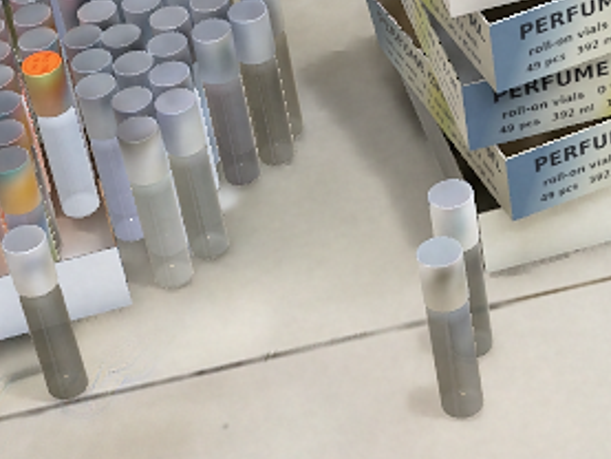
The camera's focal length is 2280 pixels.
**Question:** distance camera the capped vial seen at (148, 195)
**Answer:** 95.8 cm.

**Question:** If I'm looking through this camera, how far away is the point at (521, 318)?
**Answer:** 94.4 cm.

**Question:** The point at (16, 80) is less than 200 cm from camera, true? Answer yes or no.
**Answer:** Yes.

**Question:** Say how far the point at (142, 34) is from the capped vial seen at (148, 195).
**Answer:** 9.6 cm.

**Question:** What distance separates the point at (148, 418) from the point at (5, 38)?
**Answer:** 19.6 cm.

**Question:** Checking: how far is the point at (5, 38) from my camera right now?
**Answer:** 102.1 cm.

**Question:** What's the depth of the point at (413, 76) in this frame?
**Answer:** 100.7 cm.

